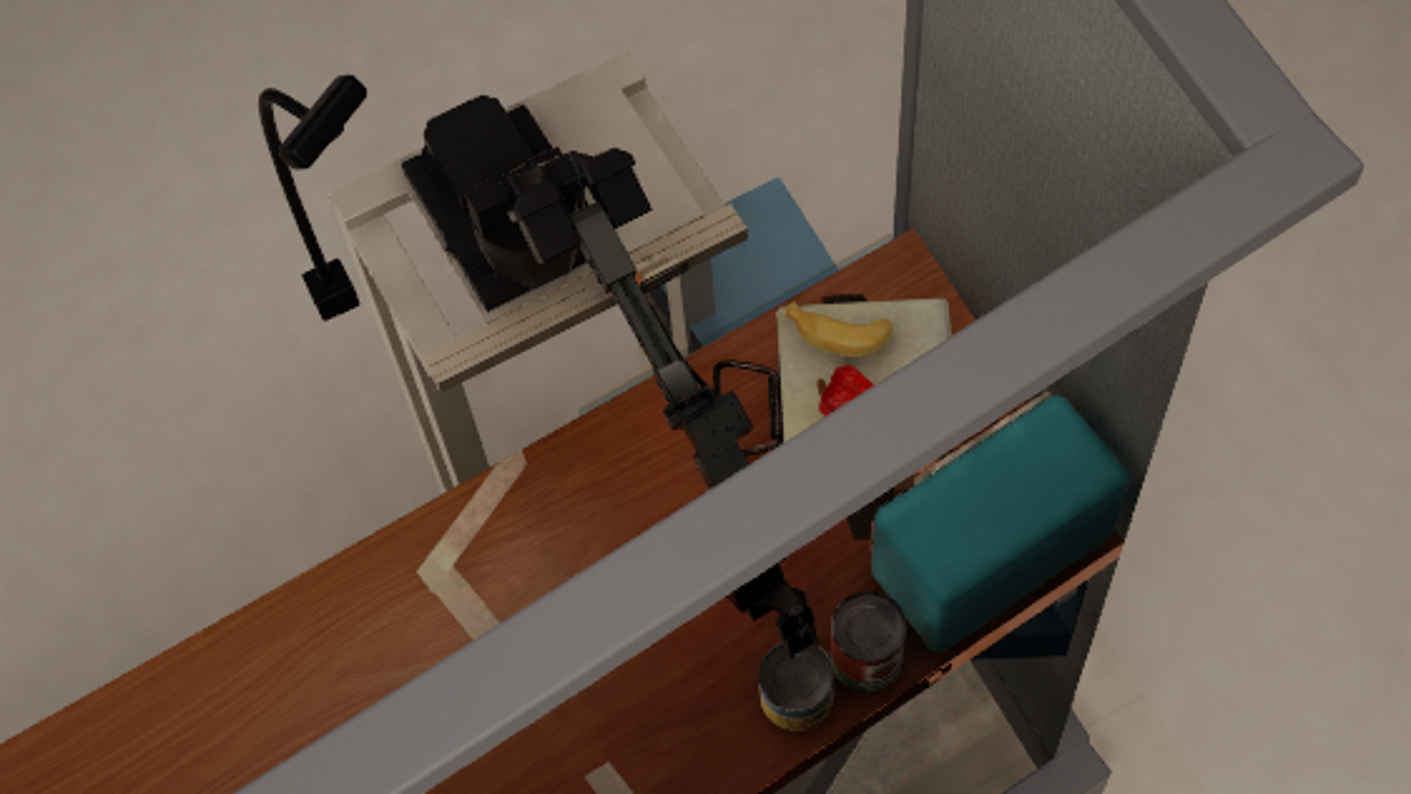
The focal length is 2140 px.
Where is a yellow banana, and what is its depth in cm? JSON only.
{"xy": [807, 322], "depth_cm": 192.1}
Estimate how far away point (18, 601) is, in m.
2.755
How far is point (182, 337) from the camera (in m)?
2.921
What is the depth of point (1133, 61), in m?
1.492
